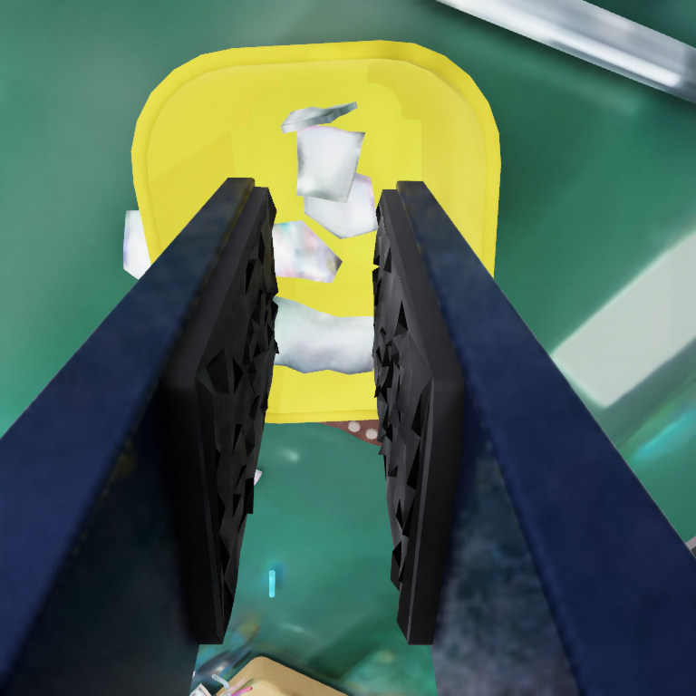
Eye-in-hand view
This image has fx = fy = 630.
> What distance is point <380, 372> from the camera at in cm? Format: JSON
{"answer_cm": 7.8}
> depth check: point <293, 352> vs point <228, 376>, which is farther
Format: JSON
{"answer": "point <293, 352>"}
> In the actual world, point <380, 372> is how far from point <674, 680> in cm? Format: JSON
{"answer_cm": 5.8}
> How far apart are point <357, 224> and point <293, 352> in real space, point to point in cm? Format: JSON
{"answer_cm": 6.2}
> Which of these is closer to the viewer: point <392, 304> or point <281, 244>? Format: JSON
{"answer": "point <392, 304>"}
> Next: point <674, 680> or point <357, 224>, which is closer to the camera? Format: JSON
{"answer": "point <674, 680>"}
